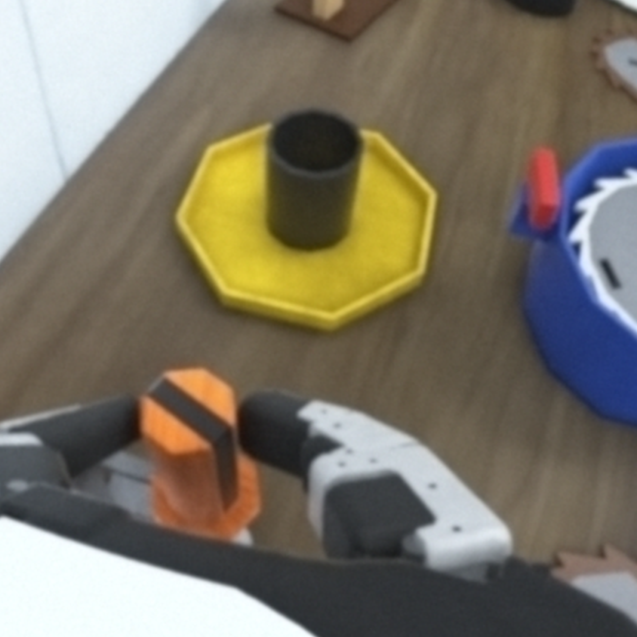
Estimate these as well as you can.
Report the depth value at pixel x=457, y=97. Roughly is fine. The depth is 61 centimeters.
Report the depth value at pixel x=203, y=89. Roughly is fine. The depth is 59 centimeters.
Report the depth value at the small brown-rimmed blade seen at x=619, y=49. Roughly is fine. The depth is 66 centimeters.
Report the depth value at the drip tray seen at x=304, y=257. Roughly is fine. The depth is 50 centimeters.
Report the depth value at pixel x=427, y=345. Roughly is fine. The depth is 47 centimeters.
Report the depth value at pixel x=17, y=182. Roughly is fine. The depth is 47 centimeters.
